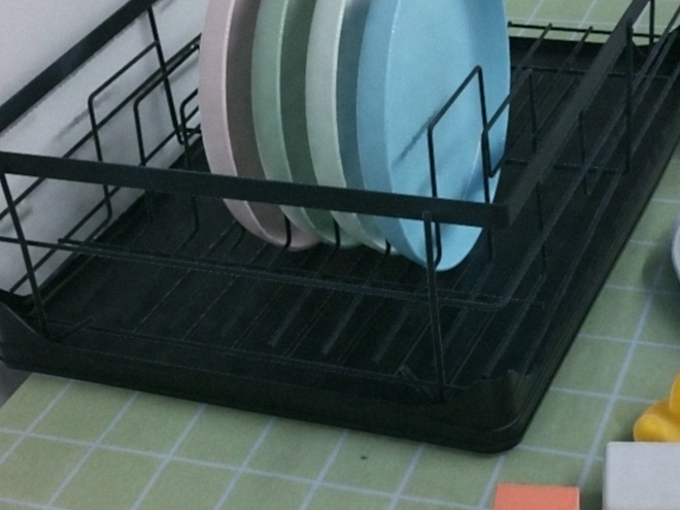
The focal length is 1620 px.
(1) How far would I have to move to get from the spot at 341,137 to the black dish rack at 605,161 in a straight line?
Solution: 16.7 centimeters
(2) Relative to the camera, is the spot at 363,479 farther off than the black dish rack at 605,161? (yes/no)
Solution: No
(3) What distance is the spot at 125,201 from the camera at?
Solution: 98.4 centimeters
